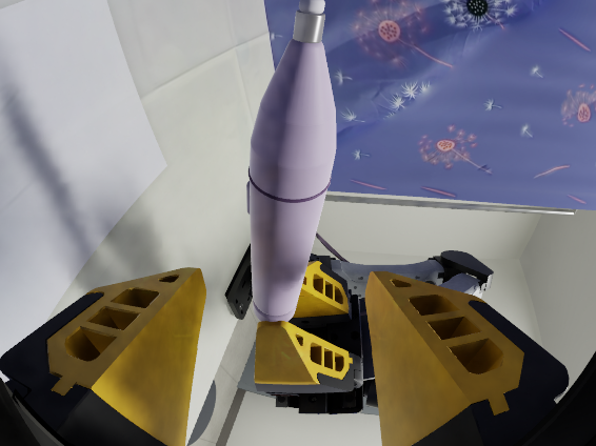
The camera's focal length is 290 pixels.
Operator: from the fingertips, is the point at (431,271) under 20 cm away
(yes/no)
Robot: no
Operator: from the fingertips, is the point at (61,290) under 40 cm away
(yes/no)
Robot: yes
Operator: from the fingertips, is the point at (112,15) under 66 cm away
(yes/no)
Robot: yes
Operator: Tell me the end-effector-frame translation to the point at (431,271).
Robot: right 22.9 cm, then down 25.7 cm, then forward 24.6 cm
